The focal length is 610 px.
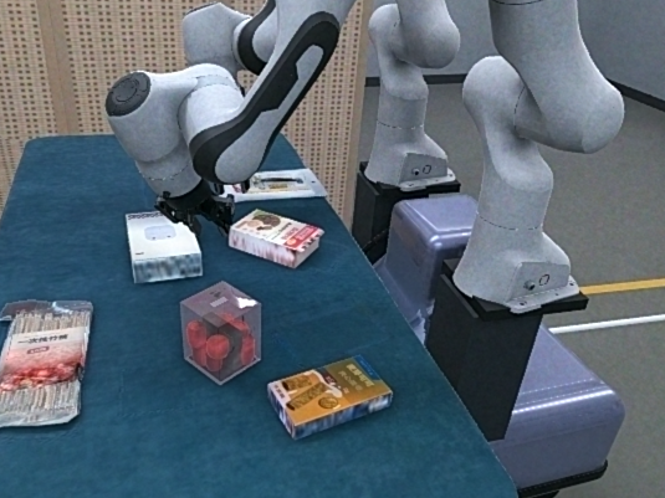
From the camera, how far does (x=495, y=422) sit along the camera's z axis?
1221mm

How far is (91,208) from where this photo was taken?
1303 mm

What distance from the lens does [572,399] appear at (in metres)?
1.381

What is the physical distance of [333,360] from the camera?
36.36 inches

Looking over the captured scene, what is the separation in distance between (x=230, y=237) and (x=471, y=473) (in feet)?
2.129

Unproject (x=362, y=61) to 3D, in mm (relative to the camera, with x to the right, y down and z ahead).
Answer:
(100, -641, 2105)

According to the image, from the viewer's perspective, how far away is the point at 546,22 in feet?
2.641

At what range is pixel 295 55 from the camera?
71.8 centimetres

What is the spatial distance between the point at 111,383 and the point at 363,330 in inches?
15.72

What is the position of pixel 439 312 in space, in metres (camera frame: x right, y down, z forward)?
(0.207, 0.124, 1.182)

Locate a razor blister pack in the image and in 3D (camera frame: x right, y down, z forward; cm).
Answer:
(282,180), at (-12.0, -16.4, 145.9)

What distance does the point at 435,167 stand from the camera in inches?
58.70

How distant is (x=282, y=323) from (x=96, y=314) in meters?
0.307

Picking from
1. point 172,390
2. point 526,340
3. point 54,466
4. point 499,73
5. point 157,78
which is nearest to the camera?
point 54,466

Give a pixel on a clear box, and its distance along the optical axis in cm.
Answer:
[233, 335], 83.7 cm

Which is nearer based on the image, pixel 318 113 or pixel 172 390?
pixel 172 390

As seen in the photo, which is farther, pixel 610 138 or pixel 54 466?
pixel 610 138

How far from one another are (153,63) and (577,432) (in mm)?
1607

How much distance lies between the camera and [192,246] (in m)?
1.097
